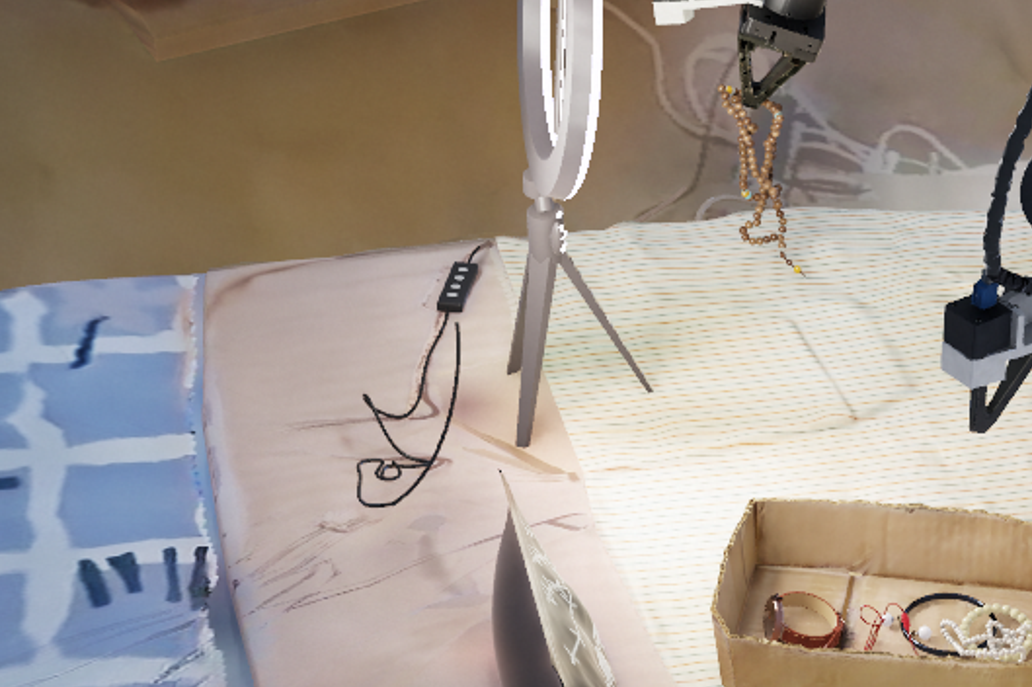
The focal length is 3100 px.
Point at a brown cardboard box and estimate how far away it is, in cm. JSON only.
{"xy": [820, 545], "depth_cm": 227.9}
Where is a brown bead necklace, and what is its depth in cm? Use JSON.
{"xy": [763, 182], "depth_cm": 257.5}
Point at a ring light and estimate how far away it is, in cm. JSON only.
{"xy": [570, 112], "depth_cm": 221.0}
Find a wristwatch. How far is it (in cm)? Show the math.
Position in the image: (810, 600)
Edges: (764, 611), (844, 628)
Span in the image = √((844 − 764)² + (628 − 611)²) = 82 px
True span ≈ 5.8 cm
Distance = focal length × true span / span in the image = 3100 × 5.8 / 82 = 219.3 cm
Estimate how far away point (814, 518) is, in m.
2.269
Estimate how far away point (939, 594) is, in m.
2.254
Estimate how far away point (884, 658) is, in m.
2.113
